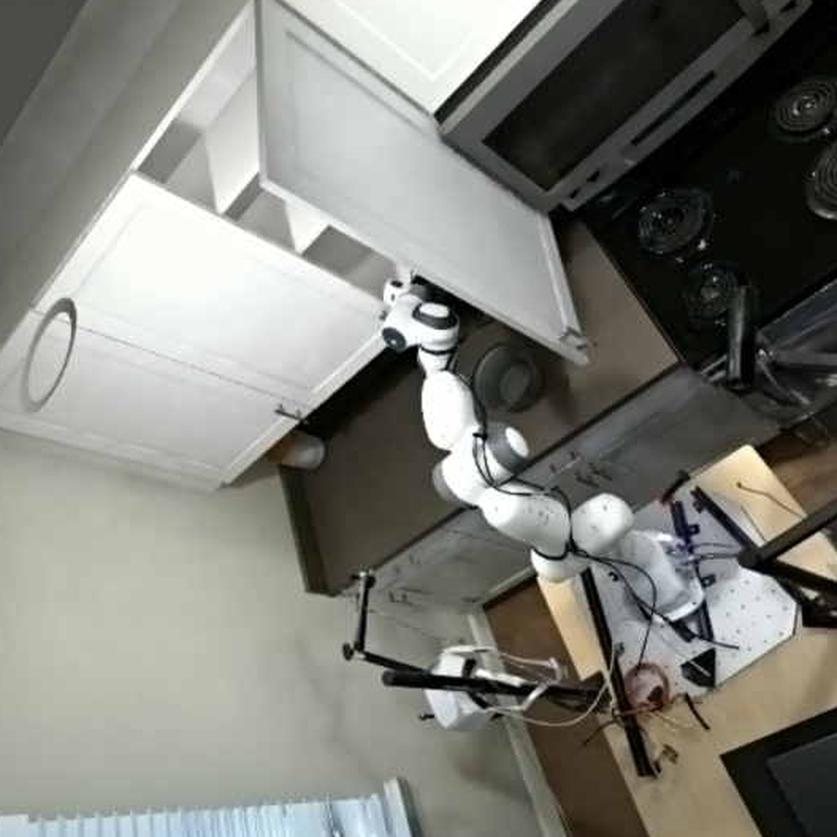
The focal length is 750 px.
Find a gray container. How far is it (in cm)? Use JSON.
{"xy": [500, 363], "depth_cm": 235.0}
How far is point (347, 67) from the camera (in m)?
1.448
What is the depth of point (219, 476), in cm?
252.2
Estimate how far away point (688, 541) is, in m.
1.855
